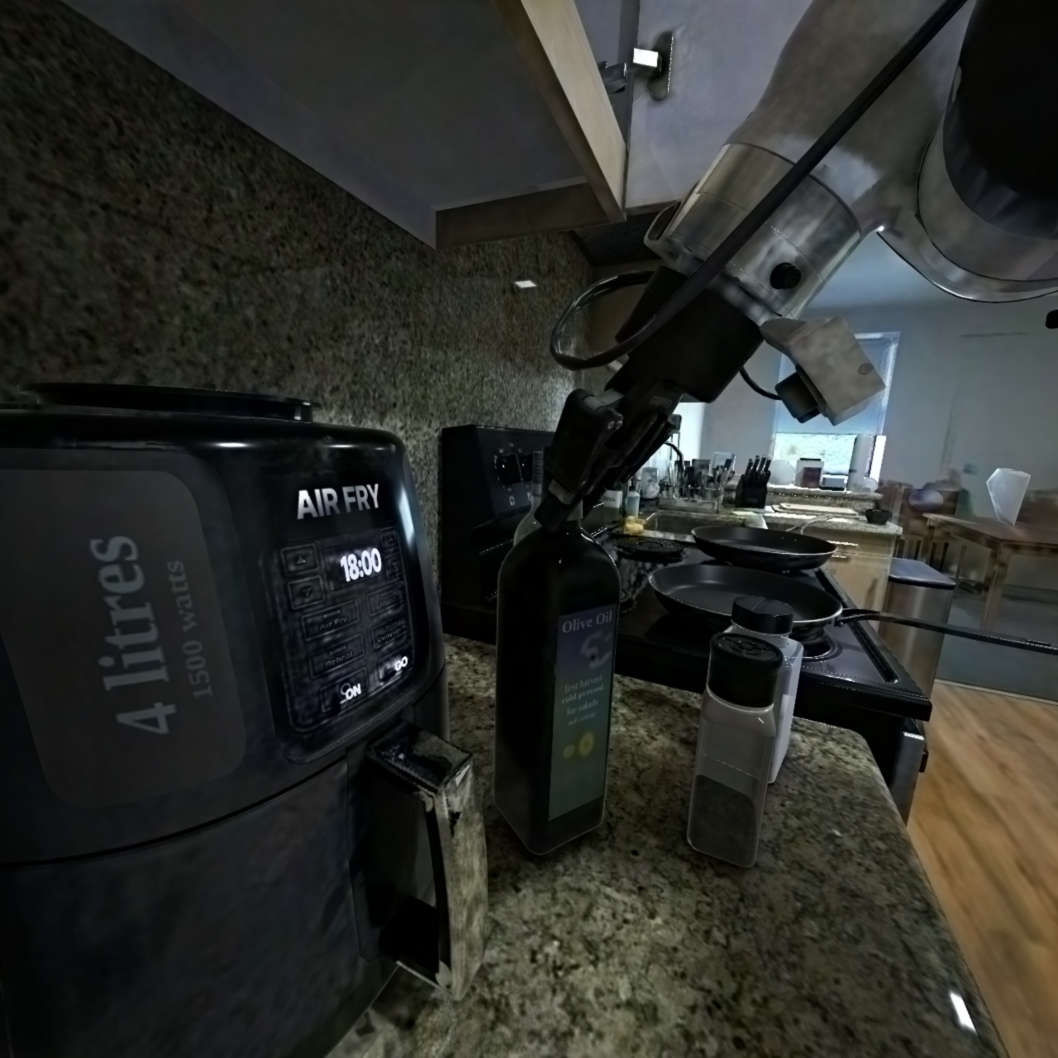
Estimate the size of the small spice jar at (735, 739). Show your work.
Real size ~ 17.7 cm
Edges: (721, 859), (748, 635)
Size in the image = sqrt((748 - 721)**2 + (859 - 635)**2) = 226 px
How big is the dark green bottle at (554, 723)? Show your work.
Real size ~ 24.5 cm
Edges: (551, 850), (560, 528)
Size in the image = sqrt((560 - 551)**2 + (850 - 528)**2) = 322 px
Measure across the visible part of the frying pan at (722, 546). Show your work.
Real size ~ 30.9 cm
Edges: (703, 552), (827, 541)
Size in the image = sqrt((827 - 703)**2 + (552 - 541)**2) = 124 px
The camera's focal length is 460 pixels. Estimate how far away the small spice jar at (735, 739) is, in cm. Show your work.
Depth = focal length * real size / size in the image = 460 * 17.7 / 226 = 36.0 cm
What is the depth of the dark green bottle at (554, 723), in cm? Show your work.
Depth = focal length * real size / size in the image = 460 * 24.5 / 322 = 35.0 cm
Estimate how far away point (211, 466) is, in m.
0.17
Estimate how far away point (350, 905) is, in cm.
22.4
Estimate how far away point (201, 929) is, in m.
0.18
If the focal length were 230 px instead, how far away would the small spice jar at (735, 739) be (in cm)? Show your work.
Depth = focal length * real size / size in the image = 230 * 17.7 / 226 = 18.0 cm
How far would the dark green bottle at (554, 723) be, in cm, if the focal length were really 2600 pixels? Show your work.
Depth = focal length * real size / size in the image = 2600 * 24.5 / 322 = 197.8 cm
